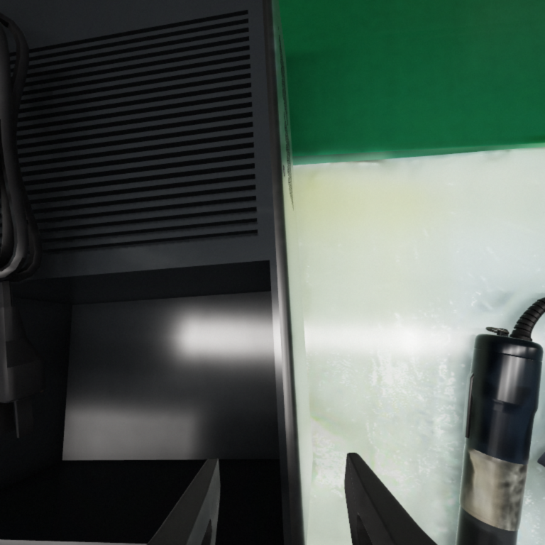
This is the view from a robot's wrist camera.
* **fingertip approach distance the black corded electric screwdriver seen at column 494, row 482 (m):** 0.084
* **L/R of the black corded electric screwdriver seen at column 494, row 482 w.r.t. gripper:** right
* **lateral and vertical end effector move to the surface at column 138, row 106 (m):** left: 0.076 and up: 0.117
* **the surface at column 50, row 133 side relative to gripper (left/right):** left
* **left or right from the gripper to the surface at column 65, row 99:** left
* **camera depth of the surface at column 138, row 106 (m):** 0.184
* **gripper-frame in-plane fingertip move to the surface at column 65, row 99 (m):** left: 0.120 and up: 0.121
